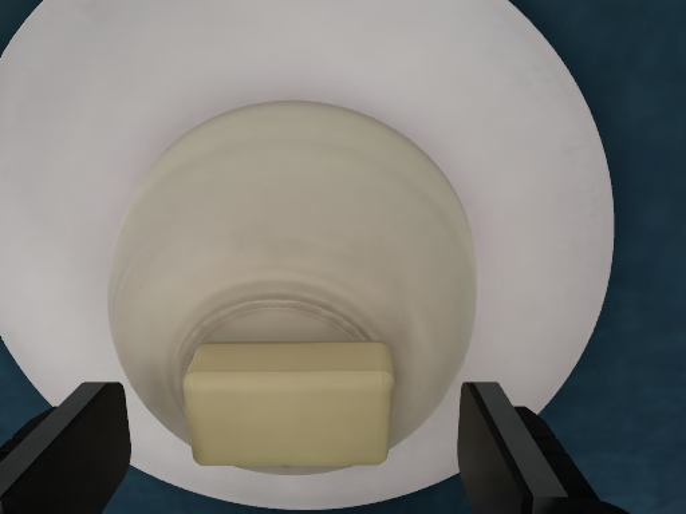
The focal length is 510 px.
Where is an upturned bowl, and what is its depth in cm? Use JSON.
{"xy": [229, 233], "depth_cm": 11.3}
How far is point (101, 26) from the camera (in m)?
0.134
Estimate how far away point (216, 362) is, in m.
0.106
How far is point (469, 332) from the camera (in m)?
0.140
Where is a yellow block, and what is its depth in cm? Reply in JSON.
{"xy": [306, 406], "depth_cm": 10.3}
